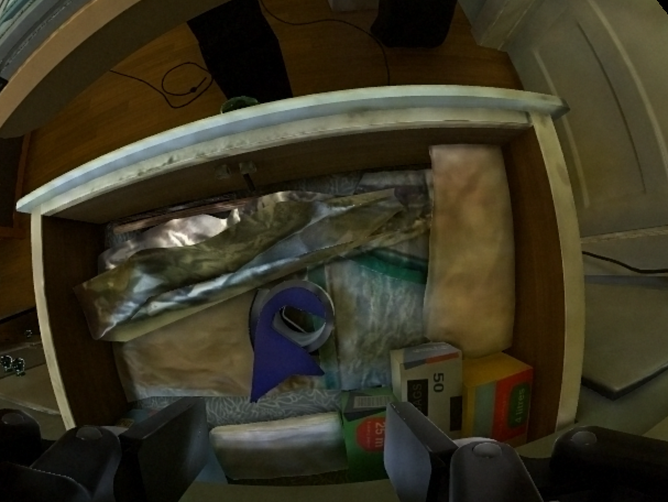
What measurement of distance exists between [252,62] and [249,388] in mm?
394

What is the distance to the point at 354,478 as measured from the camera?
0.625 ft

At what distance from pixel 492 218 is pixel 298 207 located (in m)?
0.15

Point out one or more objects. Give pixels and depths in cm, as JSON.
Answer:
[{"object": "crumpled shiny foil", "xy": [234, 263], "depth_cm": 22.4}, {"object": "black boxy container", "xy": [423, 15], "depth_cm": 79.7}, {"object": "flat grey panel", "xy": [620, 345], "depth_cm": 22.2}, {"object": "thin reddish-brown strip", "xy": [196, 210], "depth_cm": 23.9}]

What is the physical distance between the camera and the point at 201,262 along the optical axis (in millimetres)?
207

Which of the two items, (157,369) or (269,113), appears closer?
(269,113)

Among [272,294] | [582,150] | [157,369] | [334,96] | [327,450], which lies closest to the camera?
[334,96]

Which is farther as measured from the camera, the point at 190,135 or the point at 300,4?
the point at 300,4

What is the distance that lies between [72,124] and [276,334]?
163.2 cm

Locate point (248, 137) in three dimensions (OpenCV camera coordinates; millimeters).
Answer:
(-51, -69, 168)

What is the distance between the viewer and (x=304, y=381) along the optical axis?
0.24 metres

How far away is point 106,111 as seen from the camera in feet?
3.26

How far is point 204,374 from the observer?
0.784 feet

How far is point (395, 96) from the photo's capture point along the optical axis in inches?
6.02

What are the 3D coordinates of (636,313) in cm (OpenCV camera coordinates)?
(48.6, 8.2, 30.2)

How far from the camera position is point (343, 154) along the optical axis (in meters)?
0.21

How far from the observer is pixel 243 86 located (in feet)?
1.27

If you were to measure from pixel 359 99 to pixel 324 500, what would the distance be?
232mm
